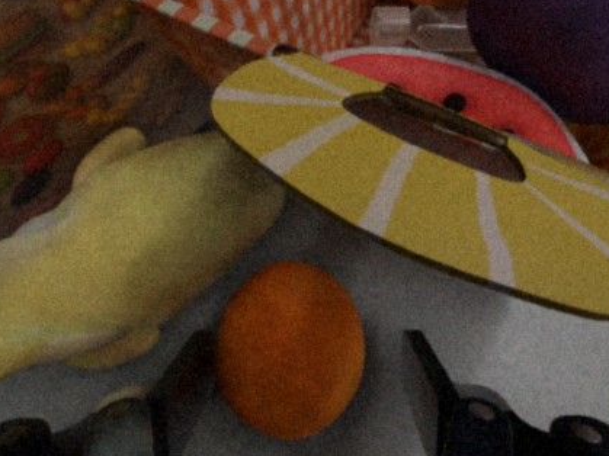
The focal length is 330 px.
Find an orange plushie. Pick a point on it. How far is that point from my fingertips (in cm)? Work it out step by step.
Where the fingertips would meet: at (309, 348), depth ≈ 12.7 cm
Orange plushie: at (300, 330), depth ≈ 10.9 cm
Forward = object depth - fingertip depth = 10.9 - 12.7 = -1.8 cm
Right of the fingertips ≈ -0.2 cm
Down from the fingertips ≈ -1.3 cm
Total distance = sqrt(forward^2 + right^2 + down^2) = sqrt((-1.8)^2 + (-0.2)^2 + (-1.3)^2) = 2.2 cm
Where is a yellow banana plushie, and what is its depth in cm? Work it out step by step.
Pixel: (103, 251)
Edges: (35, 216), (158, 339)
Size in the image = sqrt((158 - 35)^2 + (339 - 216)^2) = 174 px
Physical size ≈ 5.9 cm
Depth = focal length * physical size / size in the image = 330 * 5.9 / 174 = 11.2 cm
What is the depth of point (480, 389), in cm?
9.0
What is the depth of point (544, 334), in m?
0.15
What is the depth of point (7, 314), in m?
0.09
